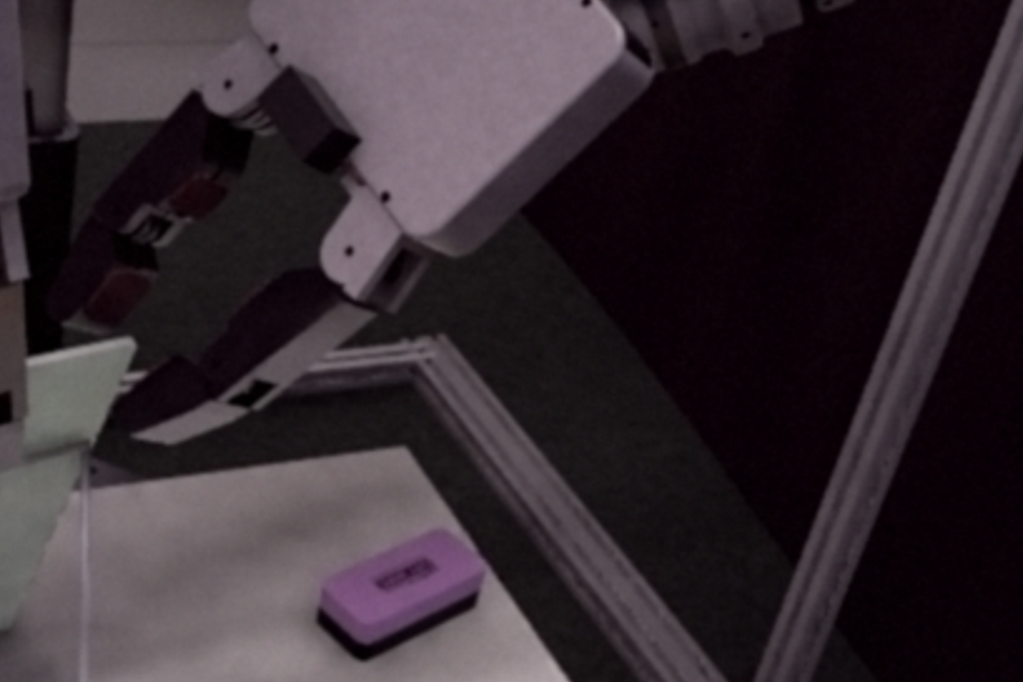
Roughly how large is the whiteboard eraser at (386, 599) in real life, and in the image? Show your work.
Real size ≈ 11.1 cm
Opposite edges: (323, 630), (475, 556)
Apparent size = √((475 − 323)² + (630 − 556)²) = 169 px
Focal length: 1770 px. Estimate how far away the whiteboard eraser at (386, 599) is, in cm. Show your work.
Depth = focal length × real size / apparent size = 1770 × 11.1 / 169 = 116.3 cm
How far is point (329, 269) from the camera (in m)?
0.768
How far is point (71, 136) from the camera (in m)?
1.255
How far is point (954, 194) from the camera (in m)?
1.592
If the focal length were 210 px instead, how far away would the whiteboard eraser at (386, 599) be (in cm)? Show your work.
Depth = focal length × real size / apparent size = 210 × 11.1 / 169 = 13.8 cm
